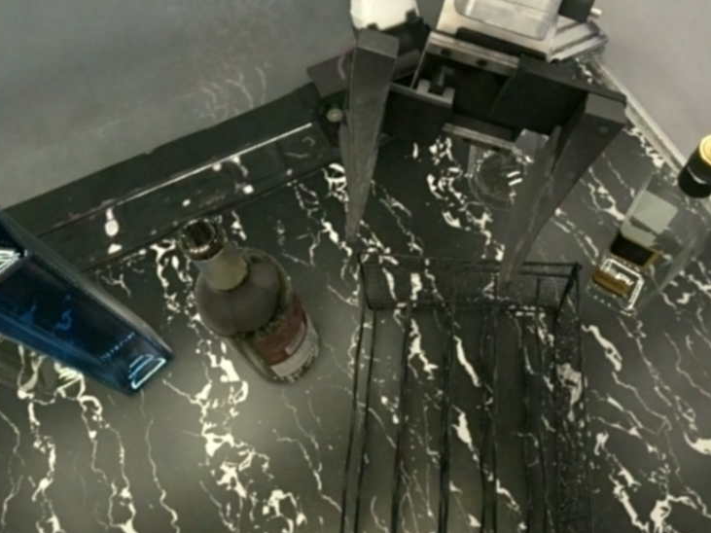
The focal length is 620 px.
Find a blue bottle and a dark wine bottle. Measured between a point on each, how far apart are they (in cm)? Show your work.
Blue bottle: pixel (81, 321), depth ≈ 49.5 cm
Dark wine bottle: pixel (240, 307), depth ≈ 46.8 cm
Gap across the image ≈ 13.6 cm
Depth gap = 49.5 − 46.8 = 2.7 cm
Distance = √(gap across the image² + depth gap²) = √(13.6² + 2.7²) = 13.9 cm
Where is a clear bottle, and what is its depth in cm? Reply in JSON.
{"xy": [680, 230], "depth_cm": 50.1}
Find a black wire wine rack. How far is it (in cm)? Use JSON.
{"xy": [376, 266], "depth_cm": 56.4}
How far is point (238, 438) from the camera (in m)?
0.616
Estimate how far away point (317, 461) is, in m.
0.604
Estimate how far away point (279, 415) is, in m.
0.626
